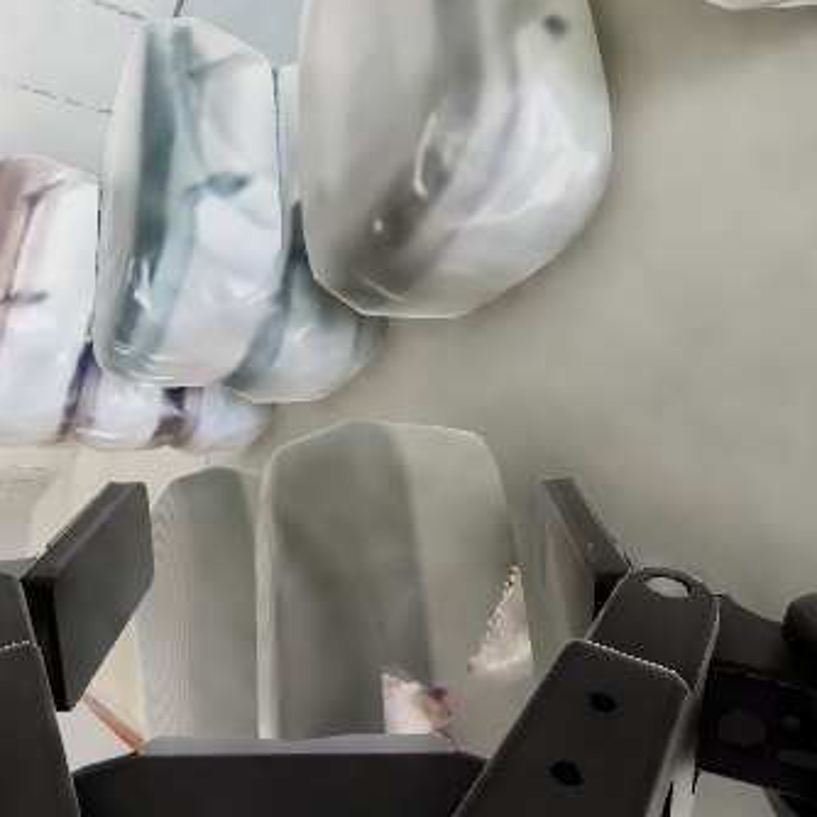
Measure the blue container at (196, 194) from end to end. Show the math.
True span ≈ 12.7 cm
Edges: (181, 386), (203, 22)
Span in the image = √((203 - 181)² + (386 - 22)²) = 365 px
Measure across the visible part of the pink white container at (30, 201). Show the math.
True span ≈ 12.9 cm
Edges: (15, 447), (47, 159)
Span in the image = √((47 - 15)² + (447 - 159)²) = 290 px
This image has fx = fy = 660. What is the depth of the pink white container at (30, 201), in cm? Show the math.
Distance = focal length · true span / span in the image = 660 · 12.9 / 290 = 29.4 cm
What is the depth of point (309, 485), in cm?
12.1
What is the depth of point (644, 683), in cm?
6.0
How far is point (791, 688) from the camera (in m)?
0.07
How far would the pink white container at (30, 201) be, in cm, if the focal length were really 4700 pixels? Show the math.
Distance = focal length · true span / span in the image = 4700 · 12.9 / 290 = 209.1 cm
